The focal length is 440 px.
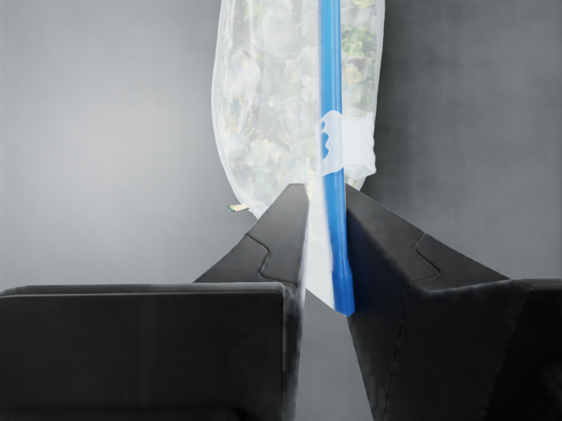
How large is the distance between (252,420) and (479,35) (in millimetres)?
271

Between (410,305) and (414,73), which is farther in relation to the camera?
(414,73)

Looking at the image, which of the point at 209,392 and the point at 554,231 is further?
the point at 554,231

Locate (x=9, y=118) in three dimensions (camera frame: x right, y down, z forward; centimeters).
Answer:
(-15.8, -5.4, 25.7)

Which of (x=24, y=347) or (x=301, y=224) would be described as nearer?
(x=24, y=347)

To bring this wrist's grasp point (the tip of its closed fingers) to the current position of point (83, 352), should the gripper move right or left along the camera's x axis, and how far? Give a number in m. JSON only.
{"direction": "left", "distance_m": 0.026}

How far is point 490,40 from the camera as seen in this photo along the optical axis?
256 mm

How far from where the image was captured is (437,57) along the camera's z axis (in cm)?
25.6

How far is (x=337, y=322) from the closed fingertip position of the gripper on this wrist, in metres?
0.154

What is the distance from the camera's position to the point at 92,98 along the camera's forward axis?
0.843ft

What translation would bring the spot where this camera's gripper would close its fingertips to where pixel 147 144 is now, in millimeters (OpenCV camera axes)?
(-86, -36, 142)

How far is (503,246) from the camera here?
0.251 metres

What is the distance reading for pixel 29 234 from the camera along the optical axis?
254 millimetres

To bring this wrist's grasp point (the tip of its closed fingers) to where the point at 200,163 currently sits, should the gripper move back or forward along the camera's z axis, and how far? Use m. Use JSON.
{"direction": "forward", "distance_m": 0.142}

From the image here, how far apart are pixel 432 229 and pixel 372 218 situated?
180mm

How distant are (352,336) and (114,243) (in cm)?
19.5

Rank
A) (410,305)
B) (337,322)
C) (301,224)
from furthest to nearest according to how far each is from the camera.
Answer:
(337,322), (301,224), (410,305)

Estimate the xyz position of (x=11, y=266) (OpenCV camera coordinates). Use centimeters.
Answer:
(-15.5, 3.2, 25.3)

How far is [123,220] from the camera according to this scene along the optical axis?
9.99 inches

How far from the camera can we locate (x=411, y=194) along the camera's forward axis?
25.3cm

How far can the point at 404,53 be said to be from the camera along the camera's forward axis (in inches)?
10.07

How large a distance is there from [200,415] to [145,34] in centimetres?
25.7

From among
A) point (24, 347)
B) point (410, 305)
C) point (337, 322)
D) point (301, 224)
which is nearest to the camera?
point (24, 347)

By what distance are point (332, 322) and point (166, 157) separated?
134 millimetres

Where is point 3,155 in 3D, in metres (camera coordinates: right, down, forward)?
(-0.161, -0.032, 0.256)

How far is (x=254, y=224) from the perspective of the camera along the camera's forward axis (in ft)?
0.270

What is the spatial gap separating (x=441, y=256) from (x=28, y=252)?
25.1 cm
